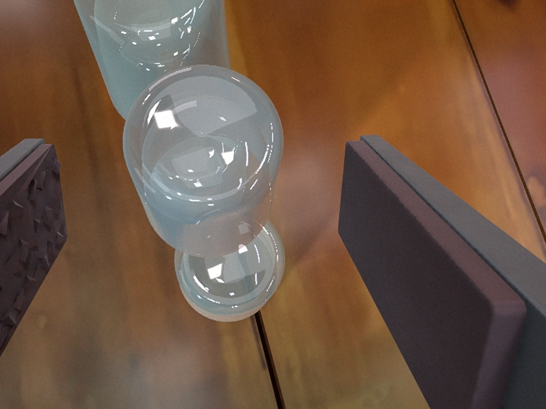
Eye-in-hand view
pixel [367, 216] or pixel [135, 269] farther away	pixel [135, 269]
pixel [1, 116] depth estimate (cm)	25.7
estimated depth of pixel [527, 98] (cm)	29.0
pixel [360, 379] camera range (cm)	24.9
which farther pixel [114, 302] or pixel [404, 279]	pixel [114, 302]
